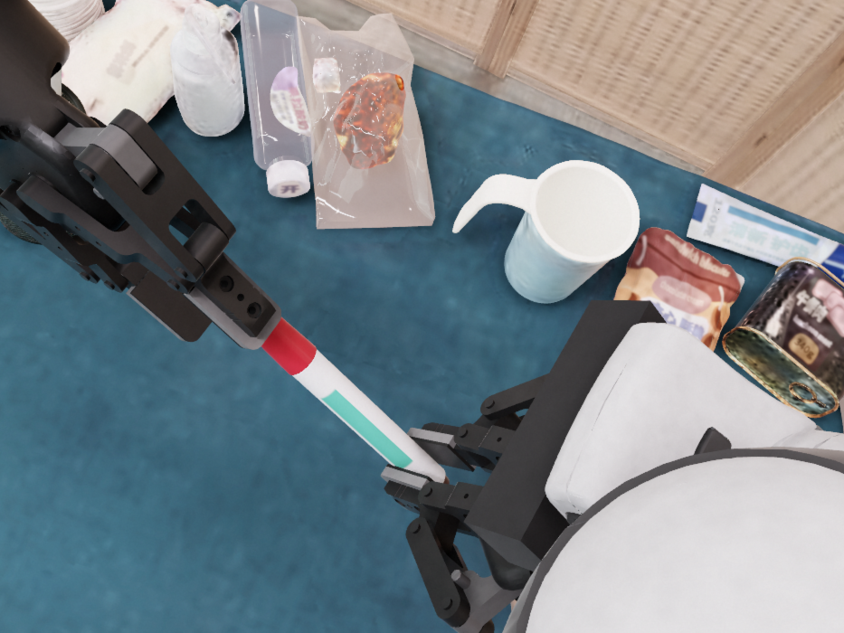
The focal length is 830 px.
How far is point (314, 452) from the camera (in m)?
0.603
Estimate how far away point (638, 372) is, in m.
0.238
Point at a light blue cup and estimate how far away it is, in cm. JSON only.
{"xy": [583, 214], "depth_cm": 64.2}
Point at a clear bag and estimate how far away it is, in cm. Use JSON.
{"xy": [374, 106], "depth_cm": 63.4}
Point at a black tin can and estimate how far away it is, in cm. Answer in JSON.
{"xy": [780, 334], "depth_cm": 63.8}
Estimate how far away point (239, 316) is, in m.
0.323
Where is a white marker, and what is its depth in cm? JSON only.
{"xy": [346, 397], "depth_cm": 38.8}
